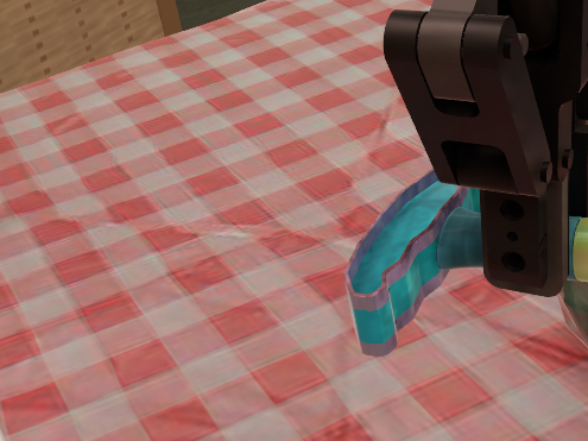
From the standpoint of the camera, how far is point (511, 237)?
28.5 cm

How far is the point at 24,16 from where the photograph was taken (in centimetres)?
127.5

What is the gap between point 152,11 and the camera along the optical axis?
1.44 metres

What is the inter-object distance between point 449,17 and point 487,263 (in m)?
0.10

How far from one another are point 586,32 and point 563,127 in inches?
1.00

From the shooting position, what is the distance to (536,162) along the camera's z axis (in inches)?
9.73

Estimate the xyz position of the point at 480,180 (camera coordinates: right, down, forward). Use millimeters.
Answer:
(44, -10, 256)

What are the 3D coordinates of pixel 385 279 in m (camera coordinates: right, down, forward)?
(0.024, 0.016, 0.290)

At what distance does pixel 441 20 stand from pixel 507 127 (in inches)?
1.15

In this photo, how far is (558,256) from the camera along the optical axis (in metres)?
0.29

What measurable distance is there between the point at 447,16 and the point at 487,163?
0.05 m

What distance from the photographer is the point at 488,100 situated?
22.3 cm

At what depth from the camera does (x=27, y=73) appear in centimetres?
129.6

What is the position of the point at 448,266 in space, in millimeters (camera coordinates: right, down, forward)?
(44, 13, 313)

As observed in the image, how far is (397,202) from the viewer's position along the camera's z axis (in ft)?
1.07

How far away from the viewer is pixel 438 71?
220mm
